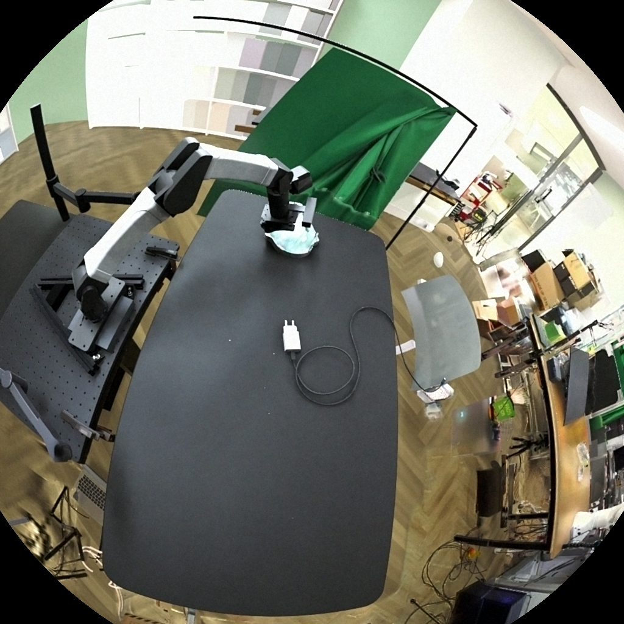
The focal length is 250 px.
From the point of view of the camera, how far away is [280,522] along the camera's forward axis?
1.384ft

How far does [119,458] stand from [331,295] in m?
0.726

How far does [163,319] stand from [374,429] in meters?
0.612

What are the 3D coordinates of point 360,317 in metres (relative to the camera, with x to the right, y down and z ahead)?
(0.149, 0.016, 0.773)

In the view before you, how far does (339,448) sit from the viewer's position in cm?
55.2

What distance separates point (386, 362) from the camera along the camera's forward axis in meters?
0.721

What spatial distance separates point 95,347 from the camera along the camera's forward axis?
438 mm

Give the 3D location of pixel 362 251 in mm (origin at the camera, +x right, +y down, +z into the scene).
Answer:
(194, -231, 939)

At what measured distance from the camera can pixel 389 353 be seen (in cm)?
74.1

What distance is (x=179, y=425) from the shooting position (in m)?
0.464

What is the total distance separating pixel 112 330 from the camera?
46.4 cm

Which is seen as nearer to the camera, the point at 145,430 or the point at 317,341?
the point at 145,430

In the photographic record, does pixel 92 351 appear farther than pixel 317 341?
No

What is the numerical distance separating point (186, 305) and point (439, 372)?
90.5cm

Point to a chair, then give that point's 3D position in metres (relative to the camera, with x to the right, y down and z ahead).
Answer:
[435, 314], at (0.535, 0.009, 1.018)

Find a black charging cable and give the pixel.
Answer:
(292, 357)

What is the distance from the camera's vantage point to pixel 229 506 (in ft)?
1.344

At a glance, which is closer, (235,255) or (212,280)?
(212,280)

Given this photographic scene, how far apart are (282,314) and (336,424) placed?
0.322 metres
